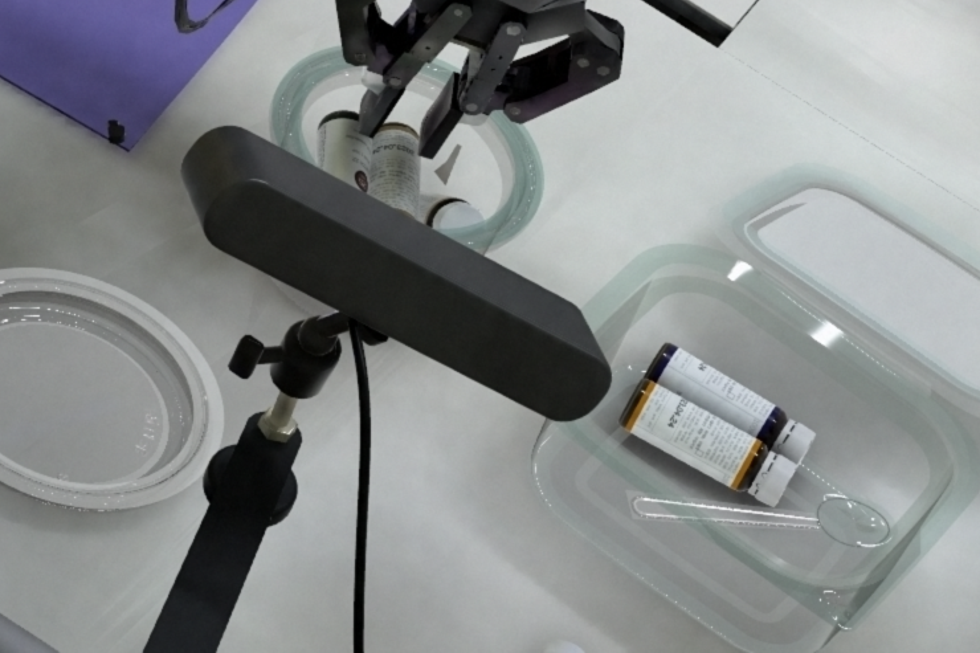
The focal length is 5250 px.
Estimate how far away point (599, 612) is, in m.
2.213
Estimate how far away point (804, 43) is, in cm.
253.4
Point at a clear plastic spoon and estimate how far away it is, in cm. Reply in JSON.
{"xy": [870, 525], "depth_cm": 230.1}
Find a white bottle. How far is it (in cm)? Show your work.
Location: (641, 417)
Endpoints: (629, 400), (758, 471)
Apparent size = sqrt((758 - 629)**2 + (471 - 400)**2) = 147 px
Real size ~ 6.4 cm
Depth = focal length * real size / apparent size = 5250 * 6.4 / 147 = 228.6 cm
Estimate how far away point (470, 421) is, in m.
2.266
